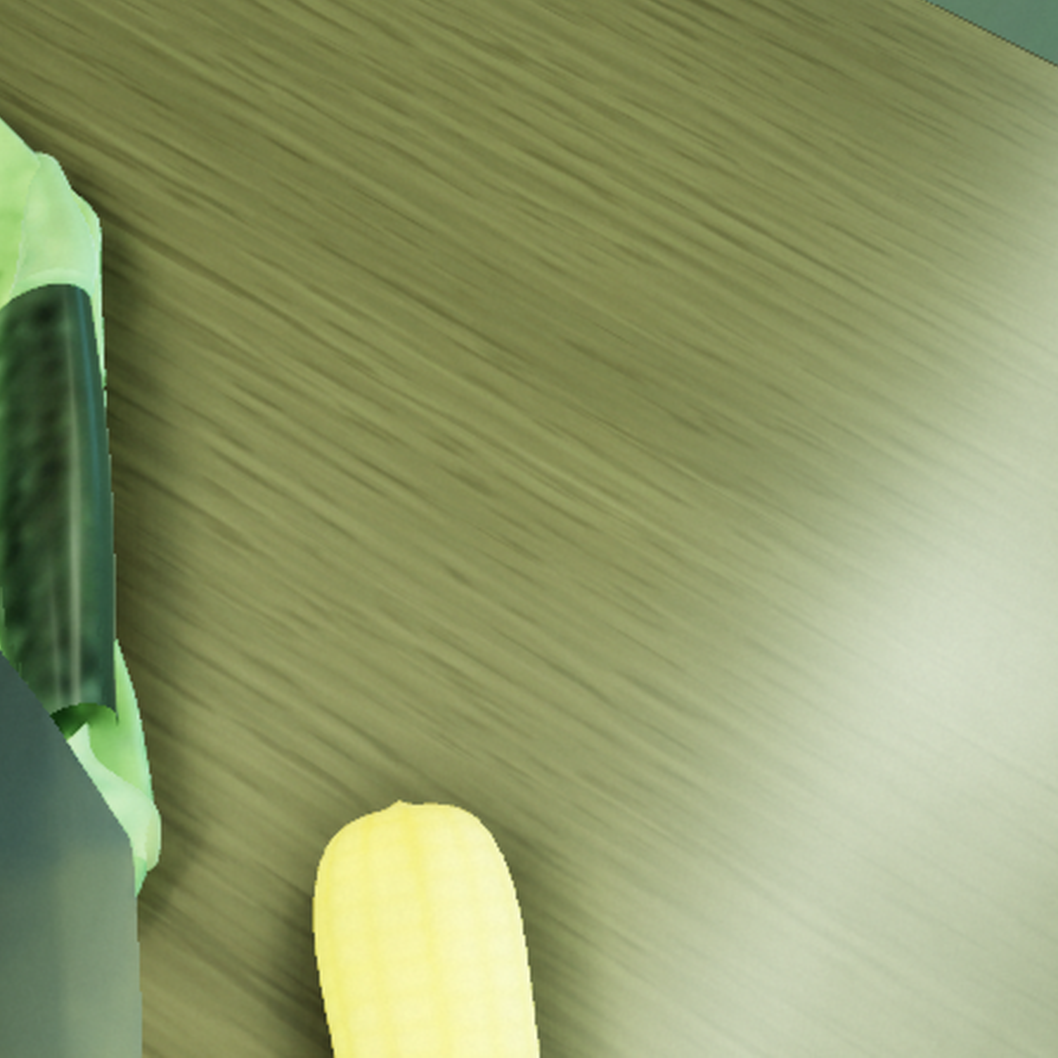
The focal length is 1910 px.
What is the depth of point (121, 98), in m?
0.222
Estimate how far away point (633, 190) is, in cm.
22.1
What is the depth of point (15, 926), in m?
0.071
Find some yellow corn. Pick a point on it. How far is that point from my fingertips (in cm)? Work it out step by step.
Where the fingertips would meet: pixel (704, 939), depth ≈ 9.2 cm
Yellow corn: pixel (455, 943), depth ≈ 15.9 cm
Forward = object depth - fingertip depth = 15.9 - 9.2 = 6.7 cm
Right of the fingertips ≈ -1.4 cm
Down from the fingertips ≈ 2.0 cm
Straight-line distance = √(forward² + right² + down²) = √(6.7² + (-1.4)² + 2.0²) = 7.1 cm
